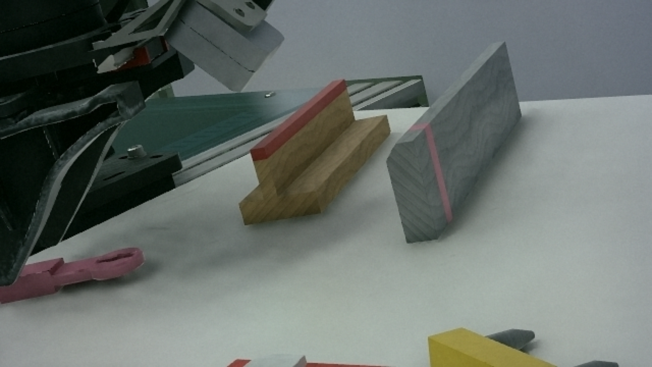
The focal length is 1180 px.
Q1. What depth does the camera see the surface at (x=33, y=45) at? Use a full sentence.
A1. In this image, the depth of the surface at (x=33, y=45) is roughly 51.1 centimetres.

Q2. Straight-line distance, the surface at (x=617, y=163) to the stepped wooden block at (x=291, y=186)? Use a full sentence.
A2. The straight-line distance between the surface at (x=617, y=163) and the stepped wooden block at (x=291, y=186) is 16.2 centimetres.

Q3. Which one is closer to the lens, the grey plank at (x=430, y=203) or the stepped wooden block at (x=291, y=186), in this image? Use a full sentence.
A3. Looking at the grey plank at (x=430, y=203) and the stepped wooden block at (x=291, y=186), the camera sits closer to the grey plank.

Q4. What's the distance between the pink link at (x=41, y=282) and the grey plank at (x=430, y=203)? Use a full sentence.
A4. The direct distance between the pink link at (x=41, y=282) and the grey plank at (x=430, y=203) works out to 19.7 centimetres.

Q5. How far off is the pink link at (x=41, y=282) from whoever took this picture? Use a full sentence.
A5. The camera is separated from the pink link at (x=41, y=282) by 56.2 centimetres.

